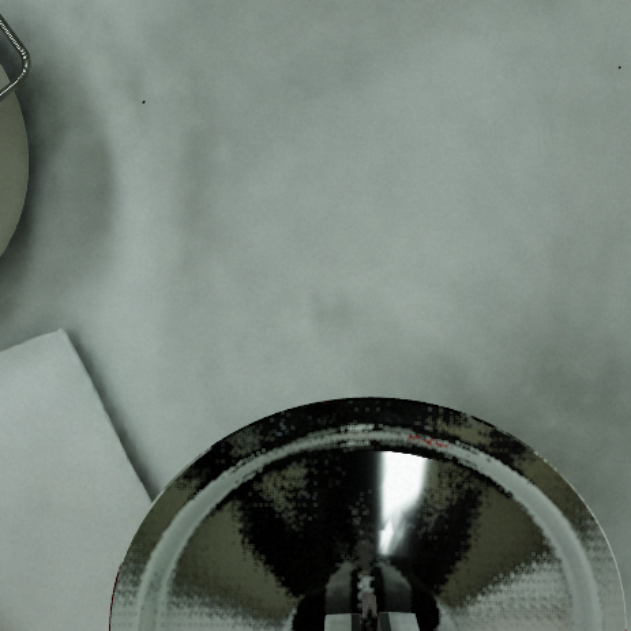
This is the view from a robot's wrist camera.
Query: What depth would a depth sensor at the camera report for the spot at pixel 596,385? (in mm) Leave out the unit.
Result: 236
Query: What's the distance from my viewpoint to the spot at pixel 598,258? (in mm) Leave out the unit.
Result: 228
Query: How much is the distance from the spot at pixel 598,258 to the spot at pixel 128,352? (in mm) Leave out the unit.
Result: 128
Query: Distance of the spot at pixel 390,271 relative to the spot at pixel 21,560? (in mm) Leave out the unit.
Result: 131
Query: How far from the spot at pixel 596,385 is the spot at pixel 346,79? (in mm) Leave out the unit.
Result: 105
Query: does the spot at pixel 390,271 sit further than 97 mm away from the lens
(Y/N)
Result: Y
